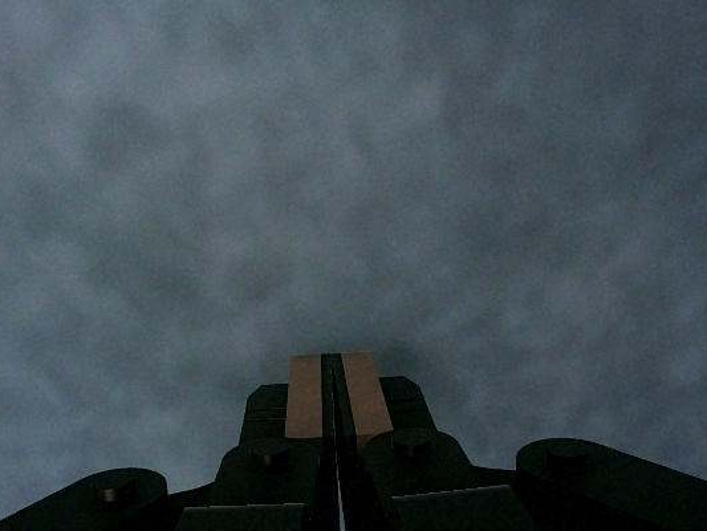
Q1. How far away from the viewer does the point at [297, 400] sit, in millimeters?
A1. 132 millimeters

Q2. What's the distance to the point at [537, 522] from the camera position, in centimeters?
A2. 10.4 centimeters

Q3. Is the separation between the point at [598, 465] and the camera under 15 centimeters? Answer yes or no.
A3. Yes

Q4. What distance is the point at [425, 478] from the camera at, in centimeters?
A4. 10.5 centimeters

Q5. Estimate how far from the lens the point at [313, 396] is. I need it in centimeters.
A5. 13.3 centimeters

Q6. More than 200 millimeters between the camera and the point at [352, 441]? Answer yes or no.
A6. No

